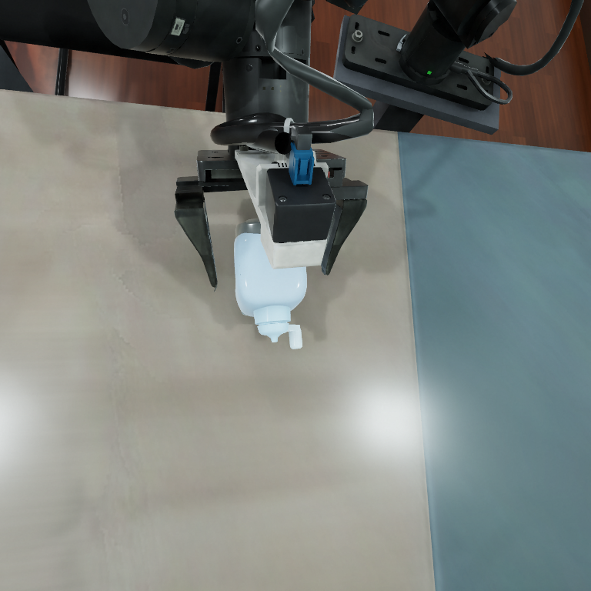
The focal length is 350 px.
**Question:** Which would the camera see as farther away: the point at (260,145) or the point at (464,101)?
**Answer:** the point at (464,101)

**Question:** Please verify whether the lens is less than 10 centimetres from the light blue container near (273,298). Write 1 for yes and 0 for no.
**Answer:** 0

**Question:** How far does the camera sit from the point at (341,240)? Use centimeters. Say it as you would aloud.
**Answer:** twenty-eight centimetres

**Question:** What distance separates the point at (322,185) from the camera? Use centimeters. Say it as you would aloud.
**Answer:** seventeen centimetres

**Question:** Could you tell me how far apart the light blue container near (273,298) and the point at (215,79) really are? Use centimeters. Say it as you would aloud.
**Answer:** seventy-eight centimetres

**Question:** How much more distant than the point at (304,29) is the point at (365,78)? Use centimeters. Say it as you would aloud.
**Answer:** twenty-one centimetres

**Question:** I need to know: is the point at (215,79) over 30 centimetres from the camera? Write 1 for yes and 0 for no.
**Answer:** 1

